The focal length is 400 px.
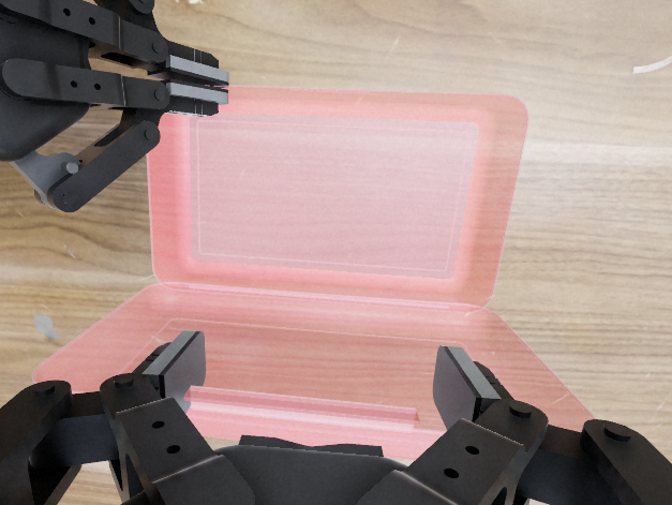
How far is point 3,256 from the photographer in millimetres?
278

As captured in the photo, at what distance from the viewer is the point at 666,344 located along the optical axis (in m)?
0.299

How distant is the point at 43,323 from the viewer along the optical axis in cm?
28.8

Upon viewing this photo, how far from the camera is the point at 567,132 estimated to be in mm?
272

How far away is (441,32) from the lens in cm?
26.0

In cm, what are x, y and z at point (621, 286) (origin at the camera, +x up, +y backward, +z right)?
(-2.8, -29.1, 18.6)

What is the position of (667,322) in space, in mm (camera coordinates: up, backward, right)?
(-52, -296, 220)

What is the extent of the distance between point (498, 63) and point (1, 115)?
259 millimetres

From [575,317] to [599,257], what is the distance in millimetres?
43

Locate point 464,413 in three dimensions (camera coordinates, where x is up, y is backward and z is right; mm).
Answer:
(-47, -113, 35)

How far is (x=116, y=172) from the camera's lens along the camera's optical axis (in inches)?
6.78

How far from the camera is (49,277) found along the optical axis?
0.281 metres

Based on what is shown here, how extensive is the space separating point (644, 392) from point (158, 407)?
0.350 meters

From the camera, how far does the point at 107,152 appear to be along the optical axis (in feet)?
0.552

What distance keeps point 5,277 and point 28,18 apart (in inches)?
9.17

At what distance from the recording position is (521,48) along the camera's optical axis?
0.864 feet
